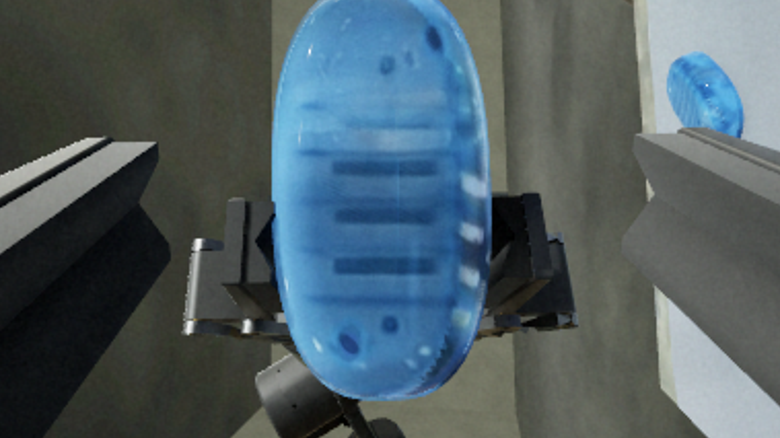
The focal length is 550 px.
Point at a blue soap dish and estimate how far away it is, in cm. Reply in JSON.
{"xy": [394, 237], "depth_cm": 13.3}
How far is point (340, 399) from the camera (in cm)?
41.7
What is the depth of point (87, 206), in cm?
6.8
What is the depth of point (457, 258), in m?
0.133
